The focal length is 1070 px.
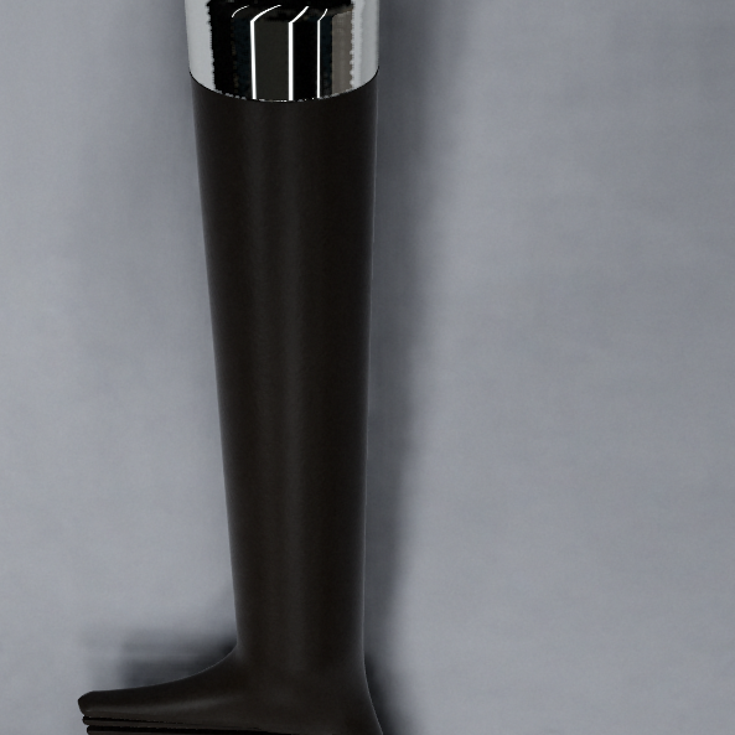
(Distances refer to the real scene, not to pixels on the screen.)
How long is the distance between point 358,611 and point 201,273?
0.052 metres

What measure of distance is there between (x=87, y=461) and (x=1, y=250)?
3.4 cm

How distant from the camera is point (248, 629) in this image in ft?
0.484

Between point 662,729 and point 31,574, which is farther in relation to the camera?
point 662,729

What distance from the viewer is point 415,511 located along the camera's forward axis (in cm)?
15.7

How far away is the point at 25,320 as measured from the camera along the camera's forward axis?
139 mm

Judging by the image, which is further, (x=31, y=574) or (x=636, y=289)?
(x=31, y=574)

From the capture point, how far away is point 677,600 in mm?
168

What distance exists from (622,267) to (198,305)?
5.4cm

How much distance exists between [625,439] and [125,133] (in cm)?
7.9

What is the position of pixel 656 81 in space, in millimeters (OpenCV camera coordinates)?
(33, -32, 122)

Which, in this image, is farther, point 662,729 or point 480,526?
point 662,729

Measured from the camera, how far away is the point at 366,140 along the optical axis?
0.349 ft

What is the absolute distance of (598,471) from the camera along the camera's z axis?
154 millimetres

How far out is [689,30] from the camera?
0.119m

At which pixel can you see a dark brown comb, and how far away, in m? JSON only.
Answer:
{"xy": [298, 341], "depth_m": 0.115}

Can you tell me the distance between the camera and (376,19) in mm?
101

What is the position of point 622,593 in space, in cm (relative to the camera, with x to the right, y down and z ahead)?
(4.0, 3.5, 16.7)
